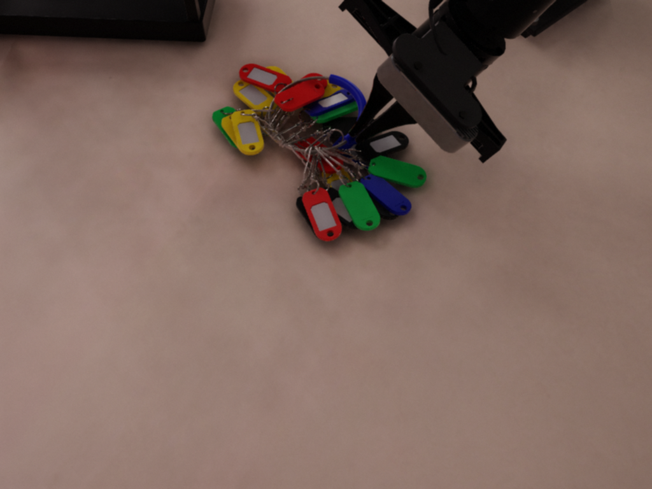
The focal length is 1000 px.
Point <348, 113> is less than 100 cm from camera, true?
a: No
b: Yes
Answer: b
Point <484, 138> is less than 50 cm from camera, true?
a: Yes
b: No
Answer: b
Point <294, 149> is less than 40 cm from camera, true?
a: Yes
b: No
Answer: b
Point <316, 200> is less than 130 cm from camera, true?
a: Yes
b: No
Answer: a
Point <374, 30> is less than 200 cm from camera, true?
a: Yes
b: No
Answer: a
Point <152, 15> is less than 150 cm from camera, true?
a: No
b: Yes
Answer: b
Tell me the distance from the viewpoint to point <377, 79>.
a: 120.4 cm
b: 190.4 cm
c: 48.2 cm
d: 76.2 cm
Answer: d
Checking: how far is point <294, 149> from point <348, 113>?
a: 6.3 cm
b: 3.2 cm
c: 1.6 cm
Answer: a
